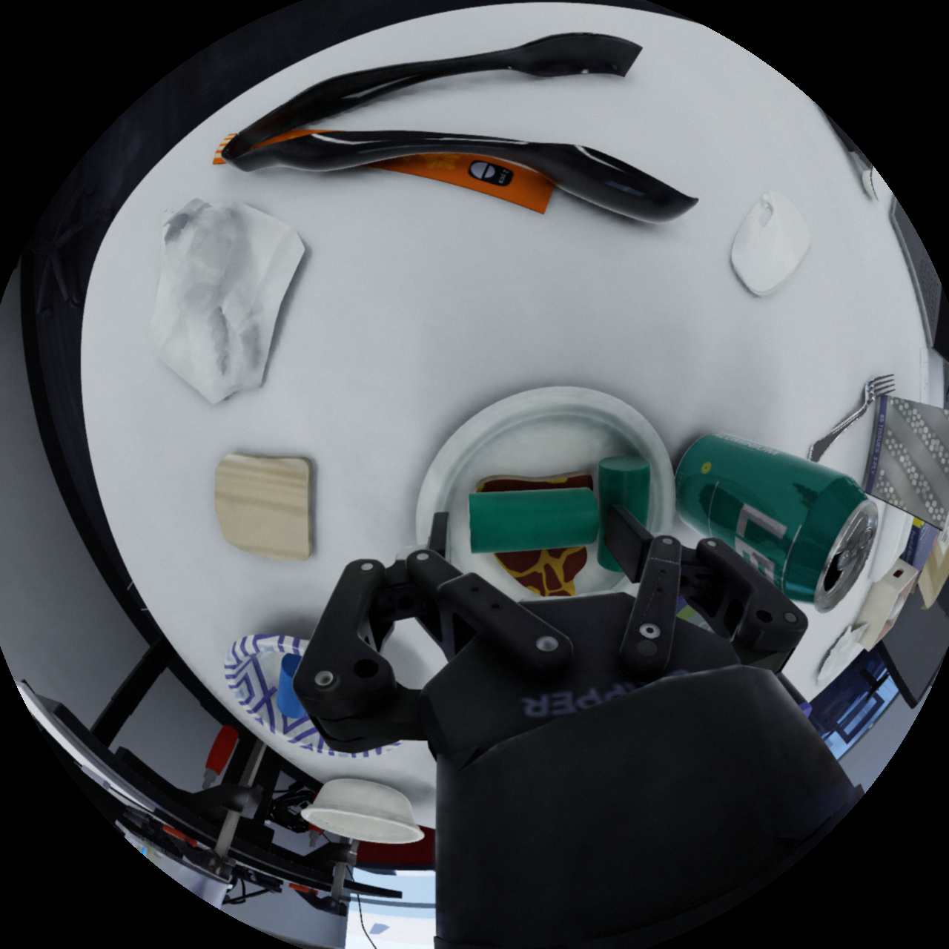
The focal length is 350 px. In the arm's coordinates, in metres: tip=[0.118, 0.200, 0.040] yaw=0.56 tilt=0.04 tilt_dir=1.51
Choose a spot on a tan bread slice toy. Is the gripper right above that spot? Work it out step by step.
Tan bread slice toy: pixel (266, 490)
Going straight down, the gripper lands at: (522, 508)
Gap right in the image ~ -0.146 m
Gap up in the image ~ 0.012 m
Image right, in the arm's axes = (cos(yaw), sin(yaw)) = (cos(0.56), sin(0.56)) = (0.847, 0.531)
Image up, in the arm's axes = (-sin(yaw), cos(yaw)) = (-0.531, 0.847)
Move = gap right * image right + gap up * image up = -0.146 * (0.847, 0.531) + 0.012 * (-0.531, 0.847) = (-0.130, -0.067) m
New position = tip + move = (0.118, 0.200) + (-0.130, -0.067) = (-0.012, 0.133) m
Length of the move = sqrt((-0.130)**2 + (-0.067)**2) = 0.146 m
Lined up (within 0.02 m)? 0.146 >= 0.02, so no
